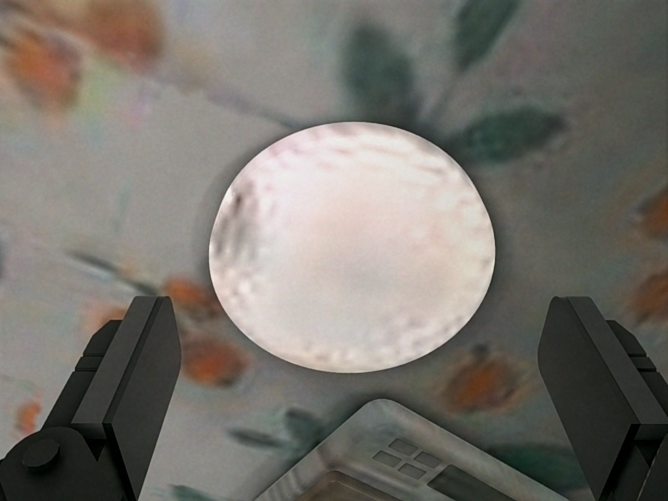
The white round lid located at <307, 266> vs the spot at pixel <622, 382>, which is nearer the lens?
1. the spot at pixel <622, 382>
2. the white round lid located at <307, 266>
1.
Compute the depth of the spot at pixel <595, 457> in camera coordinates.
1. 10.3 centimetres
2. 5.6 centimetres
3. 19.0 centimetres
1.
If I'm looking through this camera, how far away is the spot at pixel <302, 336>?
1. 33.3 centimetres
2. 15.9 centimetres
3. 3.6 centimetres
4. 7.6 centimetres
2.
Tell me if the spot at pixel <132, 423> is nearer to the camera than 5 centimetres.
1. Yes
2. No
2.
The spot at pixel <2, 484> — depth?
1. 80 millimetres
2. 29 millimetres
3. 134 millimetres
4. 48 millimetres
1.
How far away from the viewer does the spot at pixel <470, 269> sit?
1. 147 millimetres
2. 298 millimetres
1.
